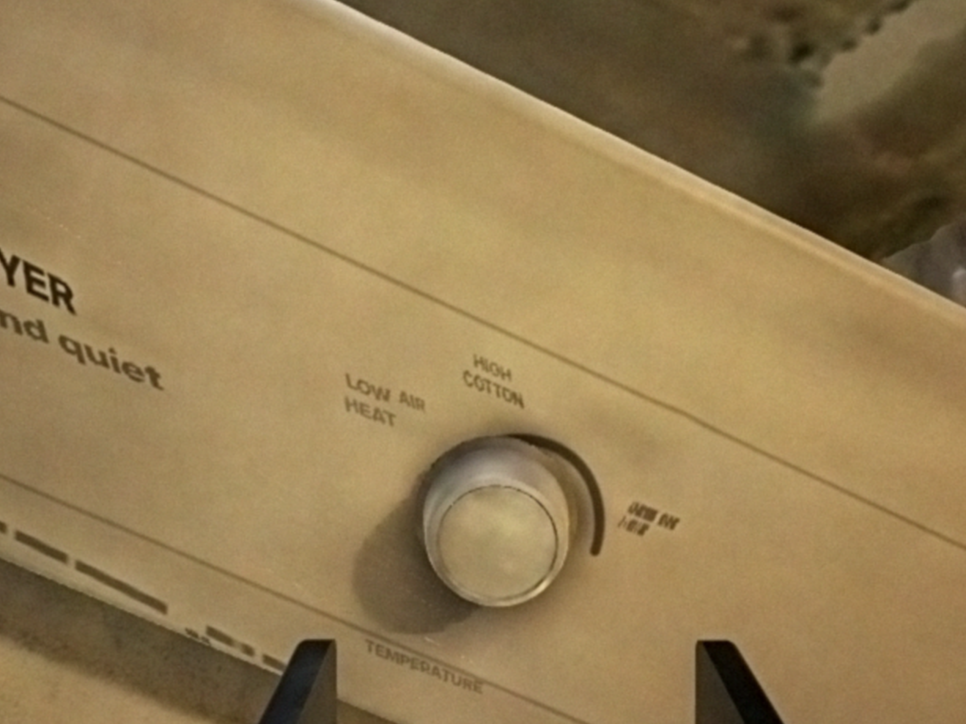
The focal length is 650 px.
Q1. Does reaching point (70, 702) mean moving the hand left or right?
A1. left

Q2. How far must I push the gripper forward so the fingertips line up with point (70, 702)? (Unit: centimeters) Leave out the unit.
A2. 7.4

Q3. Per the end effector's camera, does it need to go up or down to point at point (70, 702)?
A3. down

